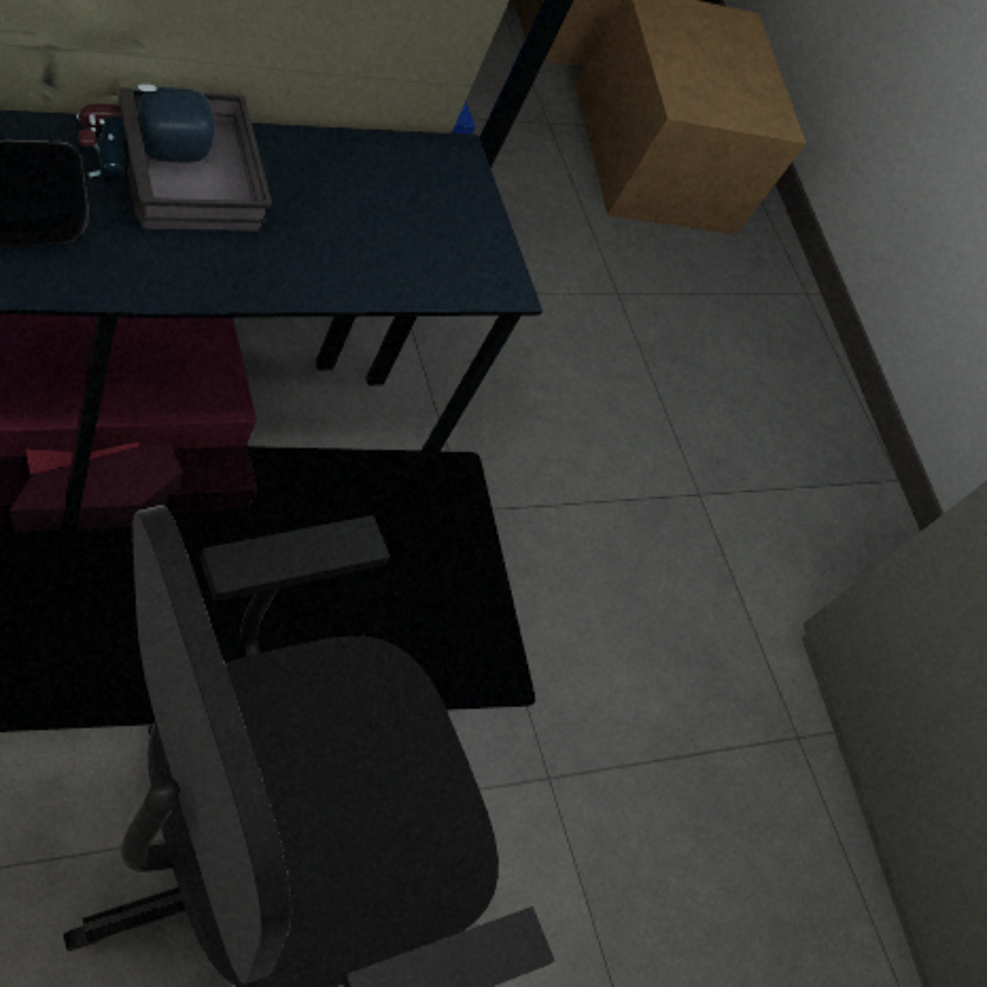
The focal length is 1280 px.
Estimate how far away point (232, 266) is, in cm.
195.6
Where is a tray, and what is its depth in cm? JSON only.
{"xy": [221, 181], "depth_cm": 203.8}
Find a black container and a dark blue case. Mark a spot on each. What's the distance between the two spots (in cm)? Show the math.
Black container: pixel (49, 194), depth ≈ 179.2 cm
Dark blue case: pixel (168, 130), depth ≈ 195.1 cm
Offset across the image ≈ 19.1 cm
Depth offset = 195.1 - 179.2 = 15.9 cm
Straight-line distance = √(offset across the image² + depth offset²) = √(19.1² + 15.9²) = 24.9 cm
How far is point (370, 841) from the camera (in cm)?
182.3
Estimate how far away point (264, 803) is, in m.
1.153
